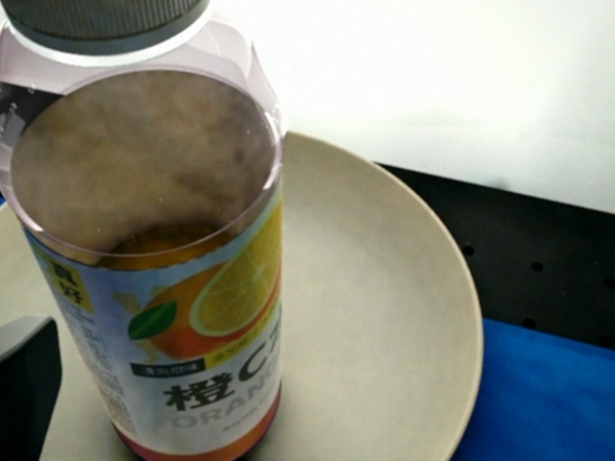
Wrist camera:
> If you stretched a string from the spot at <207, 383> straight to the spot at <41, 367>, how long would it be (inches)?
roughly 4.8 inches
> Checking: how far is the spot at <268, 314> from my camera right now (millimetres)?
roughly 220 millimetres
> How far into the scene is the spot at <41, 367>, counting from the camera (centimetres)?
roughly 10.2 centimetres
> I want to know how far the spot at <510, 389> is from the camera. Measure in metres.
roughly 0.303 metres
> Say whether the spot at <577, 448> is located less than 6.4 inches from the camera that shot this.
no
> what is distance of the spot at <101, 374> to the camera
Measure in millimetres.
roughly 223 millimetres
